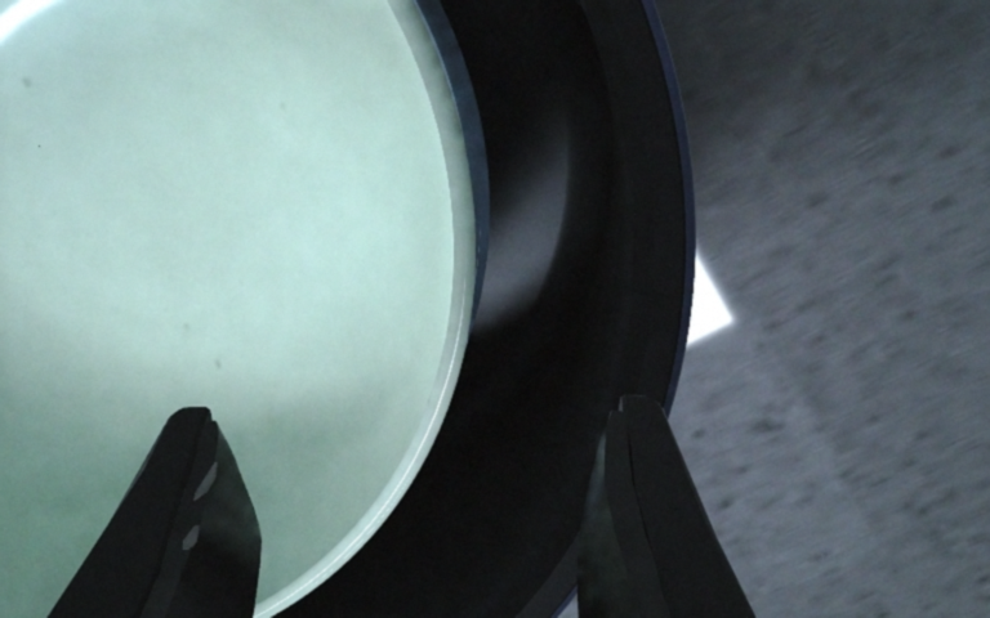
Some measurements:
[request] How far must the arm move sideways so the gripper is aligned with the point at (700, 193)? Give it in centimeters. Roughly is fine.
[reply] 5 cm right.
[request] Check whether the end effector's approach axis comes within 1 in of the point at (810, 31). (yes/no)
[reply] No.
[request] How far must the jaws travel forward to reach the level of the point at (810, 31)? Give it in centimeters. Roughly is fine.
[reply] 12 cm.
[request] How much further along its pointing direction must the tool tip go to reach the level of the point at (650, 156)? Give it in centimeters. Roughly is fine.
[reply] 4 cm.
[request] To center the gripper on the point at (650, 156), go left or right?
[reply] Right.
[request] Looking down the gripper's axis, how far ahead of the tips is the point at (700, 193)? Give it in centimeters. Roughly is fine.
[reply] 11 cm.
